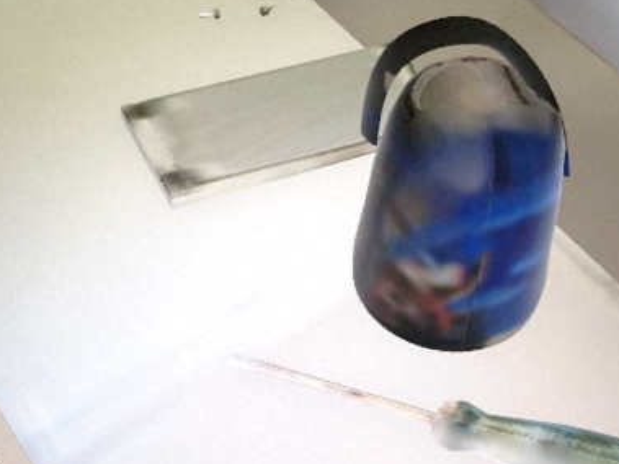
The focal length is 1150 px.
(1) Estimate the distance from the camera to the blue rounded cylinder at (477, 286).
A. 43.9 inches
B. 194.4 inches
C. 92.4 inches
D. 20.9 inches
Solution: D
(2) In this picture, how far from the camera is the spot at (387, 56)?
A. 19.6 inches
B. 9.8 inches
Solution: A
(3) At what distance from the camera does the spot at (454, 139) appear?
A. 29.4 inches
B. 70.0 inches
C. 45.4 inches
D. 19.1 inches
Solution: D
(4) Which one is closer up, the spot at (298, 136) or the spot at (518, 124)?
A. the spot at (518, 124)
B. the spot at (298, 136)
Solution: A
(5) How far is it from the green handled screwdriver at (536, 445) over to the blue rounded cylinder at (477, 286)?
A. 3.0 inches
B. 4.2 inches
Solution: A
